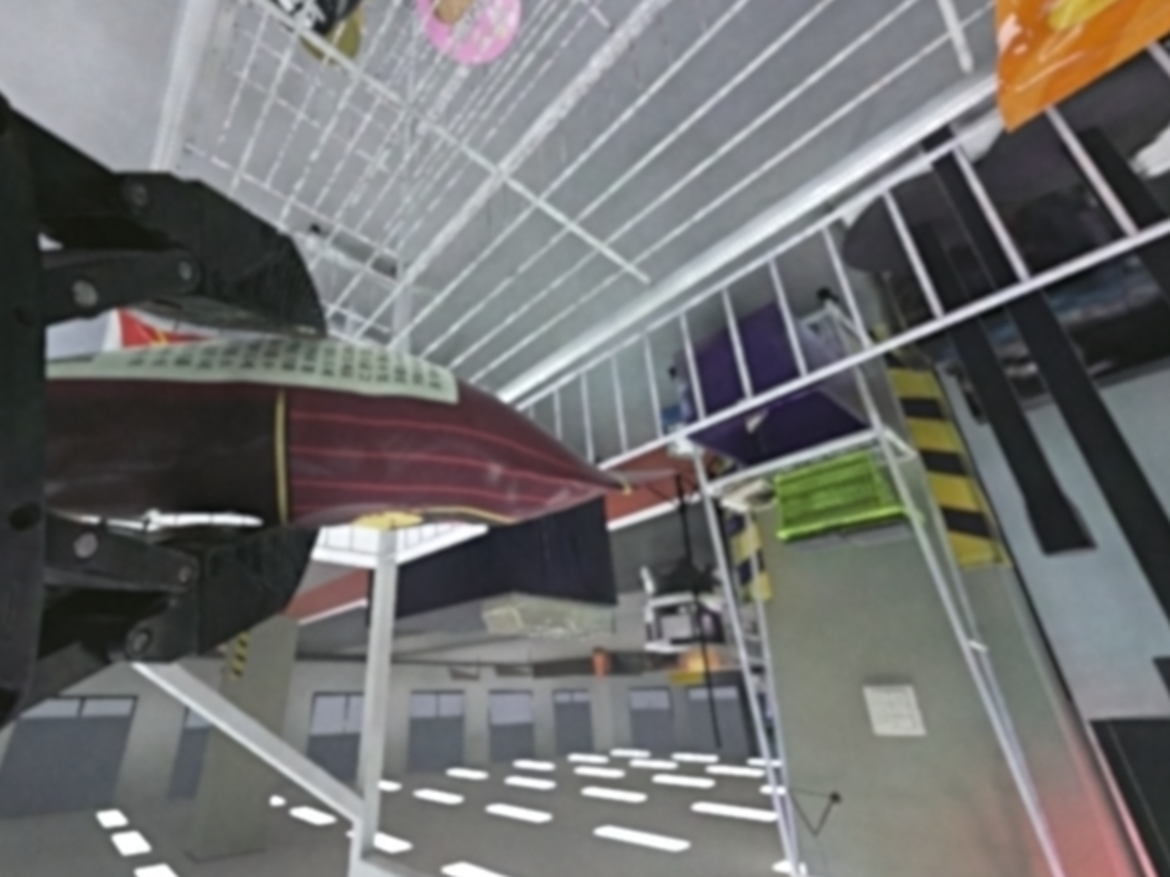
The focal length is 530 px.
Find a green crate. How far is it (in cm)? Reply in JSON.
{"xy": [844, 508], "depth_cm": 144.7}
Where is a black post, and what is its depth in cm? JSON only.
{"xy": [1010, 427], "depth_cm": 109.2}
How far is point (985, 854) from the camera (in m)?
1.235
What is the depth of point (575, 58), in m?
0.977
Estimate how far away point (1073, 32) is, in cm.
16.8
